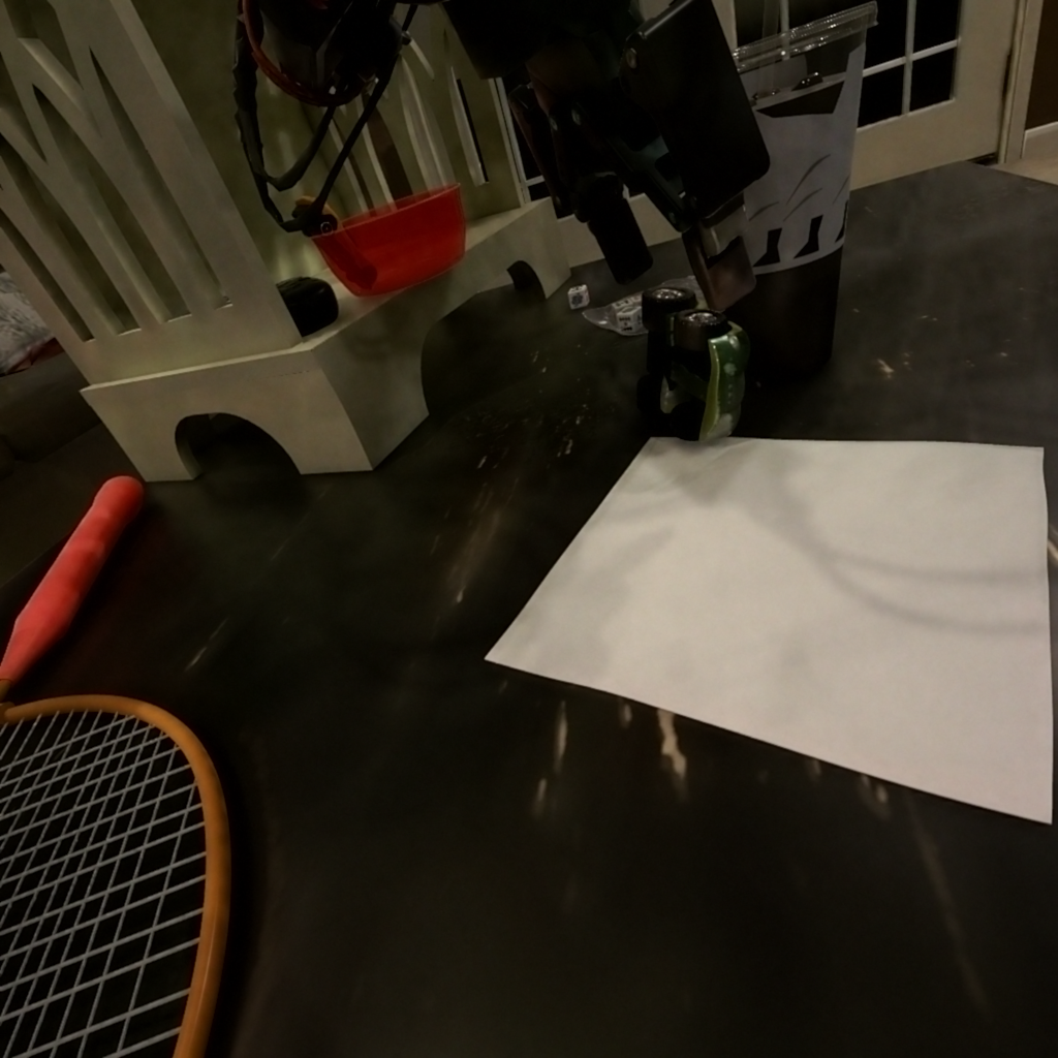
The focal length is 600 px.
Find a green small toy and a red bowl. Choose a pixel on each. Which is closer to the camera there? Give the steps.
Green small toy: at (680, 324), depth ~ 28.2 cm
Red bowl: at (429, 234), depth ~ 41.2 cm
Compare the depths: 28.2 < 41.2
Answer: green small toy
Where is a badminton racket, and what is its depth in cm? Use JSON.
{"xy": [80, 568], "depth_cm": 36.0}
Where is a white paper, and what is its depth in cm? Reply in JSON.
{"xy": [710, 547], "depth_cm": 24.2}
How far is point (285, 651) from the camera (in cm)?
27.0
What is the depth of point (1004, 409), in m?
0.26
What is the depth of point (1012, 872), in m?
0.13
